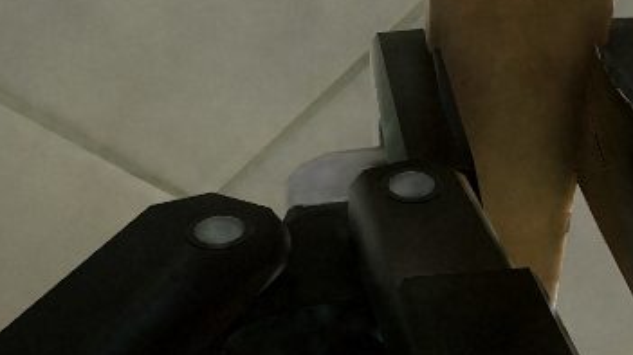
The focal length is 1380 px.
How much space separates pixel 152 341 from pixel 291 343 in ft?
0.058

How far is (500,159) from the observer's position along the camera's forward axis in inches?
6.77

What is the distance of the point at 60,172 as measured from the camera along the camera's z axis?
266 mm

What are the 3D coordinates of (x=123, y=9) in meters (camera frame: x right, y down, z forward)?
(-0.034, -0.030, 0.241)

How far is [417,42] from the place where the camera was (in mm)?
164

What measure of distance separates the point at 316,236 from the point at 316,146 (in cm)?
13.7

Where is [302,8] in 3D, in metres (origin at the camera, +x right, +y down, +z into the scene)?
(-0.003, -0.030, 0.244)

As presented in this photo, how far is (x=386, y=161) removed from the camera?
0.142 meters

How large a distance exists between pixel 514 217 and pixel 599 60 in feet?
0.099

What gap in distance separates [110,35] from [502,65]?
0.102 metres

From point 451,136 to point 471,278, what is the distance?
39mm

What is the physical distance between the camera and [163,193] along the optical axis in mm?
272

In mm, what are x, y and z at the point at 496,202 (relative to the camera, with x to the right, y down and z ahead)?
(23, 3, 177)

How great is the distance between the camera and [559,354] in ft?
0.315

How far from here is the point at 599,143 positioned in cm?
15.8

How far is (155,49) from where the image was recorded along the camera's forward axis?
24.7 cm

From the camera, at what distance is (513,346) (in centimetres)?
9.7
